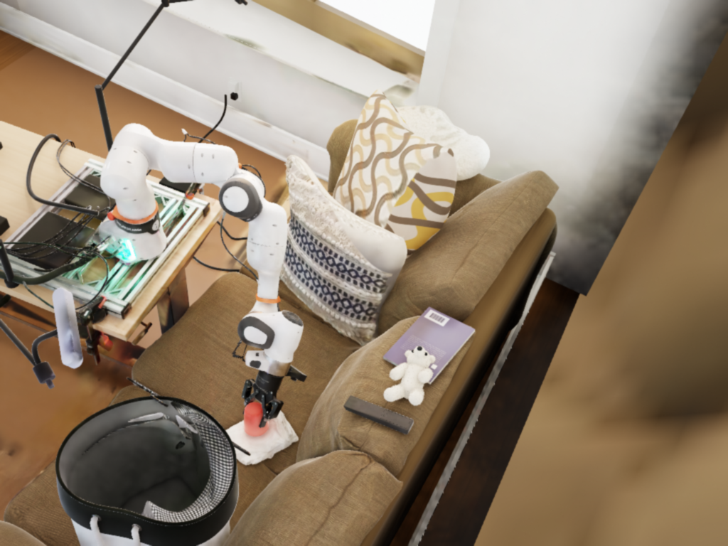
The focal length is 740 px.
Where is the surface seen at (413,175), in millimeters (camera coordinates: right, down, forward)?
(157, -308, 2364)

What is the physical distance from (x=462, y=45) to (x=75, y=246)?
158.3 centimetres

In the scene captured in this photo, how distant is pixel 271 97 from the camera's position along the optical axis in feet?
11.591

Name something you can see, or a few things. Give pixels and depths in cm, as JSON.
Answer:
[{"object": "white teddy bear", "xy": [411, 382], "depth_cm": 193.6}, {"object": "red cup", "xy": [254, 410], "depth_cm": 219.4}, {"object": "remote", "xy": [367, 413], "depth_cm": 190.6}, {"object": "fringed throw pillow", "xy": [324, 262], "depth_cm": 237.6}]

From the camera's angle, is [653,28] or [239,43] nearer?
[653,28]

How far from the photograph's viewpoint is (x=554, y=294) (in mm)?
3354

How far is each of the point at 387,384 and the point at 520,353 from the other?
1.283 m

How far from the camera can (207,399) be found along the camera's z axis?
91.23 inches

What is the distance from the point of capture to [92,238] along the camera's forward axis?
7.576 ft

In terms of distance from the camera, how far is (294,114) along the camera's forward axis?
352.7 centimetres

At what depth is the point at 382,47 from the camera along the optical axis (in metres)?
3.277

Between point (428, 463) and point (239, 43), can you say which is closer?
point (428, 463)

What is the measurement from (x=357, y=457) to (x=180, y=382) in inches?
30.70

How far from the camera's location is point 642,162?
9.121 ft

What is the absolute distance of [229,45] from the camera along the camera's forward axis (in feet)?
11.286

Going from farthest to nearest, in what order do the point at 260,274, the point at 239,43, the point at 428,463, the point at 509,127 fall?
the point at 239,43, the point at 509,127, the point at 428,463, the point at 260,274

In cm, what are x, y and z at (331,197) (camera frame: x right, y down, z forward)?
(-10.4, -24.1, 239.2)

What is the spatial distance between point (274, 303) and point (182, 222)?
0.439 meters
